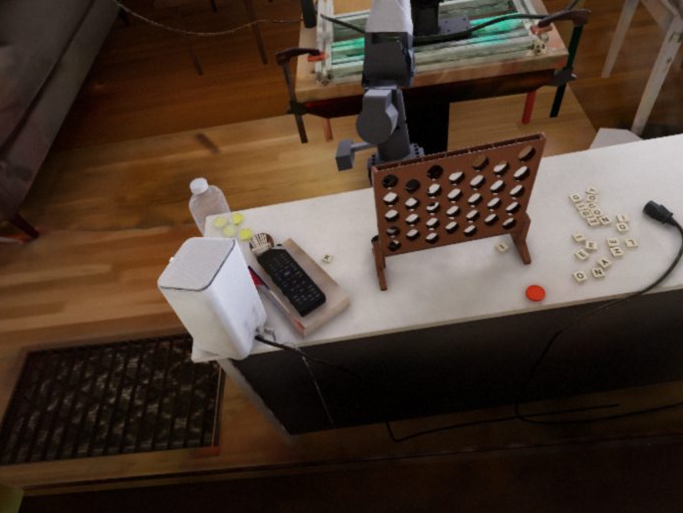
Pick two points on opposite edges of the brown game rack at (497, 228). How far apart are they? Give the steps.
Real size ≈ 25.3 cm
Opposite edges: (377, 227), (529, 199)
Size in the image = √((529 − 377)² + (227 − 199)²) = 155 px
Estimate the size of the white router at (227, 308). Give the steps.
Real size ≈ 20.6 cm
Opposite edges: (183, 243), (252, 345)
Size in the image = √((252 − 183)² + (345 − 243)²) = 123 px
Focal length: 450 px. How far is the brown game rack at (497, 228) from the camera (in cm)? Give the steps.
Depth = focal length × real size / size in the image = 450 × 25.3 / 155 = 73.5 cm
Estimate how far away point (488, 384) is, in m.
1.052
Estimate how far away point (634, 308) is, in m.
0.813
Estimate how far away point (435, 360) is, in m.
0.915
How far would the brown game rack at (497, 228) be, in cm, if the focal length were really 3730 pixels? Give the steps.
Depth = focal length × real size / size in the image = 3730 × 25.3 / 155 = 608.8 cm
